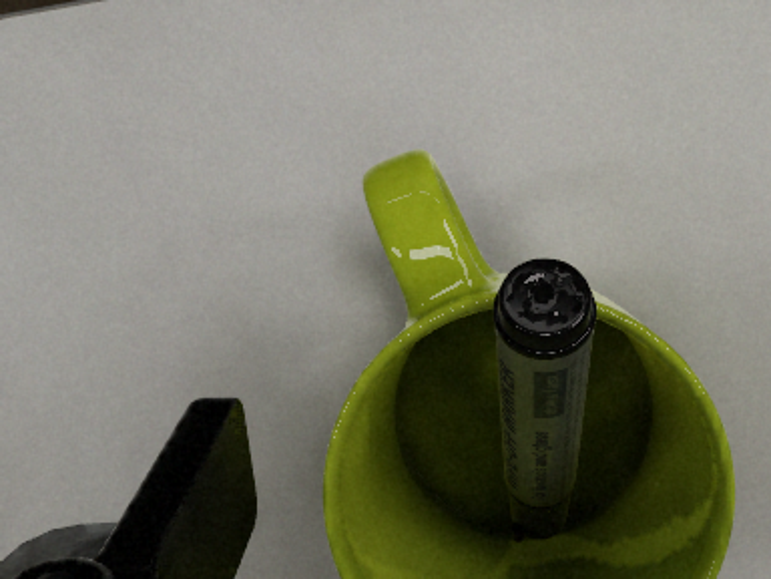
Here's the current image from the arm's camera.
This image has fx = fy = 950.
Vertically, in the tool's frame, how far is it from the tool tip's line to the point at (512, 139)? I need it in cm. 0.6 centimetres up.
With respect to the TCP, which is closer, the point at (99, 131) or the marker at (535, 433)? The marker at (535, 433).
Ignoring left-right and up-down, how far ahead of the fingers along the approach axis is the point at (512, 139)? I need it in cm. 14.5 centimetres.
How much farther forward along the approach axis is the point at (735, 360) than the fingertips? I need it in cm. 12.2 centimetres.
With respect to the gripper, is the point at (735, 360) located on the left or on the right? Right.
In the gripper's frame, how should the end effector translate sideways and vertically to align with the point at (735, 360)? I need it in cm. 6.3 centimetres right and 5.7 centimetres down.
